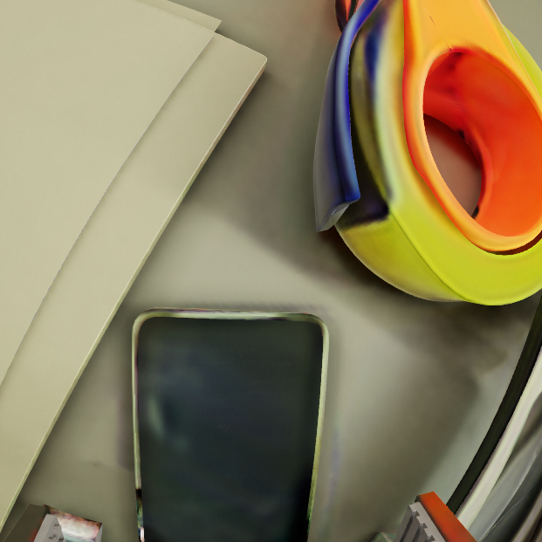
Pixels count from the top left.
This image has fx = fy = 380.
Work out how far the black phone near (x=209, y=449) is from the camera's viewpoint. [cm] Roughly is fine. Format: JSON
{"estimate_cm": 14}
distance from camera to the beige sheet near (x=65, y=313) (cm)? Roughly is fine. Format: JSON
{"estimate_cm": 13}
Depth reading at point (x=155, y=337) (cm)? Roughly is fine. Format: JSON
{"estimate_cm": 14}
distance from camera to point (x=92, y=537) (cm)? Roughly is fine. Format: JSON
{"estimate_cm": 13}
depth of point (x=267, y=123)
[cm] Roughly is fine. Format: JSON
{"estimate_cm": 16}
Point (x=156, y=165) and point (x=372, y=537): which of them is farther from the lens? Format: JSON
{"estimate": "point (x=372, y=537)"}
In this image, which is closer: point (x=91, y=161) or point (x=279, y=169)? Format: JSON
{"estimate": "point (x=91, y=161)"}
